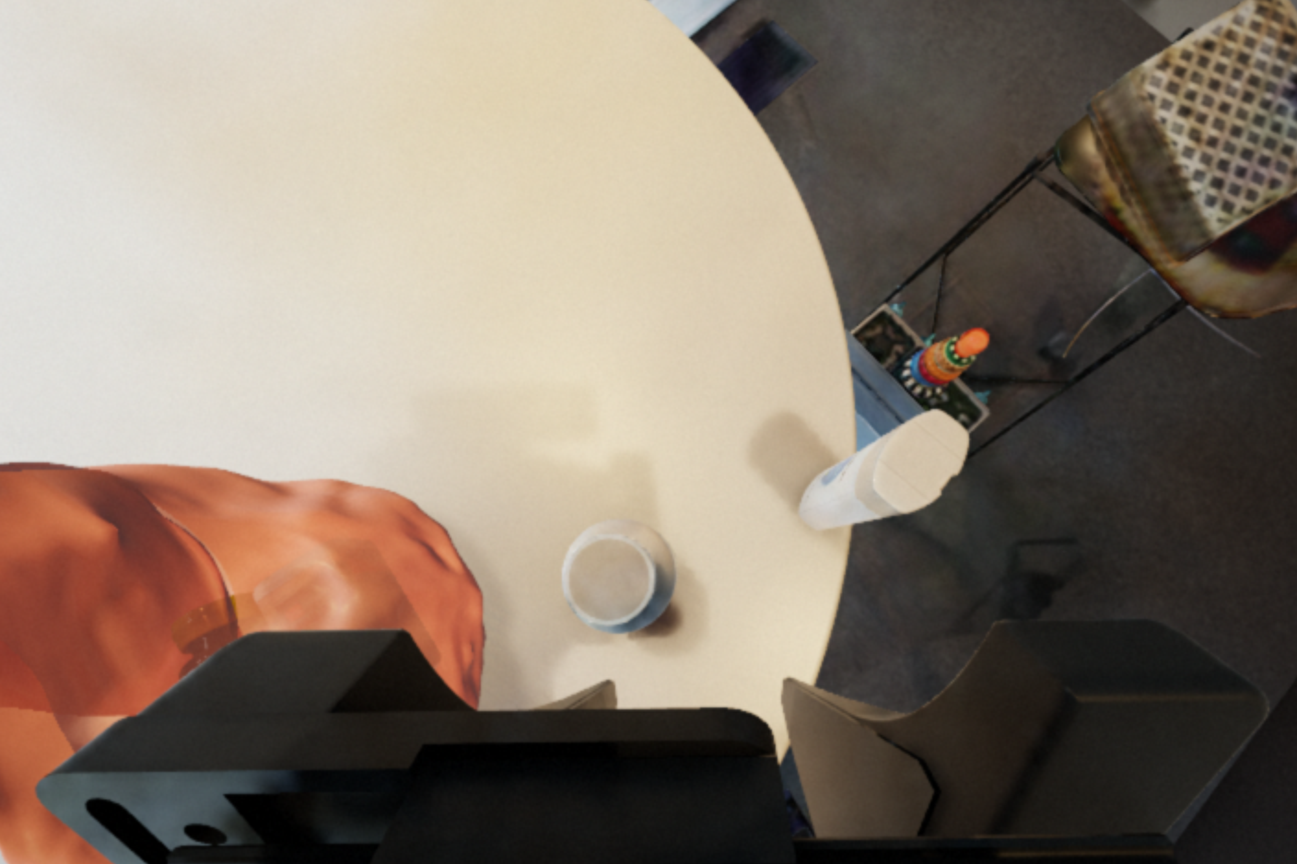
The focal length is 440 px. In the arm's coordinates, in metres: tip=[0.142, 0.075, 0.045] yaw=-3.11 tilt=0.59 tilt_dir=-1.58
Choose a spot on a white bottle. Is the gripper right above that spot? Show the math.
White bottle: pixel (828, 496)
Spot straight below the gripper: (692, 625)
Error right in the image ≈ 0.071 m
Error up in the image ≈ 0.074 m
Image right, in the arm's axes = (cos(yaw), sin(yaw)) = (cos(-3.11), sin(-3.11)) = (-1.000, -0.032)
Image up, in the arm's axes = (-sin(yaw), cos(yaw)) = (0.032, -1.000)
Move = error right × image right + error up × image up = 0.071 × (-1.000, -0.032) + 0.074 × (0.032, -1.000) = (-0.069, -0.076) m
Goal = tip + move = (0.142, 0.075) + (-0.069, -0.076) = (0.073, -0.001) m
Length of the move = √((-0.069)² + (-0.076)²) = 0.103 m
Lined up (within 0.02 m)? 0.103 ≥ 0.02, so no
